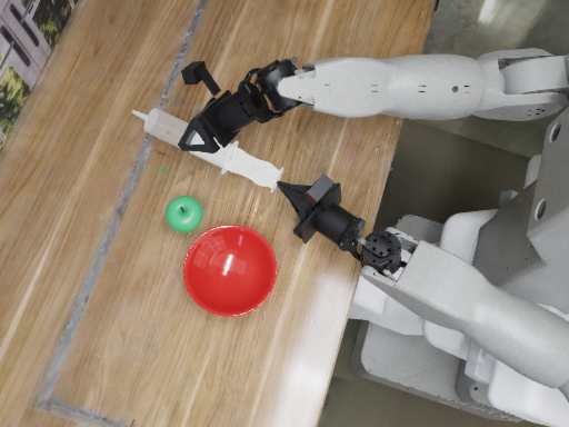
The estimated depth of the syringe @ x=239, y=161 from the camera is 98.0cm.
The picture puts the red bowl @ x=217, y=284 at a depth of 102.8cm.
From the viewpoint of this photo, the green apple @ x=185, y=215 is 101.0cm away.
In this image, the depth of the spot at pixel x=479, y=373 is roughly 103.0cm.
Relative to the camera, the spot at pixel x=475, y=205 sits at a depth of 203.6cm.
